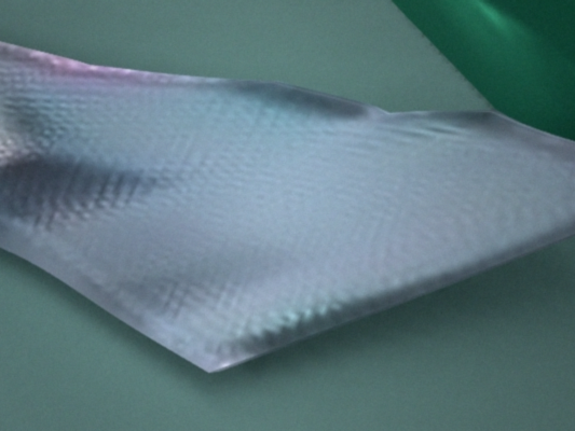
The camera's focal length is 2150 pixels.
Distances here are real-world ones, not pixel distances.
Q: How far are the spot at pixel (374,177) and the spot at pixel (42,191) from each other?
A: around 10.8 centimetres
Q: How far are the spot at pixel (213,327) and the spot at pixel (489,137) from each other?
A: around 9.7 centimetres
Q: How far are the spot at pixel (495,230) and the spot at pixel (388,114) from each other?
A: around 5.6 centimetres
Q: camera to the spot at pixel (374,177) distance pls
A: around 62.7 centimetres
